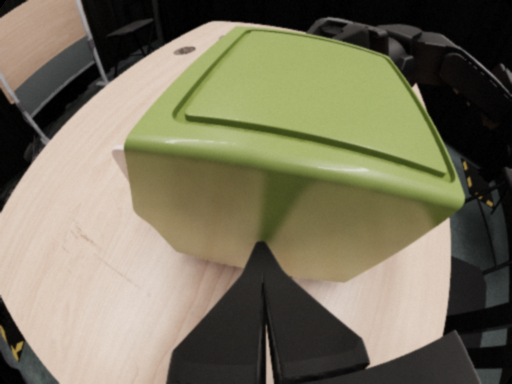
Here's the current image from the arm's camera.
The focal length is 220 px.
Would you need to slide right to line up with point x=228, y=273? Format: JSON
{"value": false}
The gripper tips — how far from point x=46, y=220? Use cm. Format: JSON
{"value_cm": 26.7}
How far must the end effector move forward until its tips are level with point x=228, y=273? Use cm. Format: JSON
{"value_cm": 3.1}
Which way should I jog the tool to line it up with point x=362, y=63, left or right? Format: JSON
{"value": "right"}
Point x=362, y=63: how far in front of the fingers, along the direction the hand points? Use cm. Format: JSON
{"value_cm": 4.4}
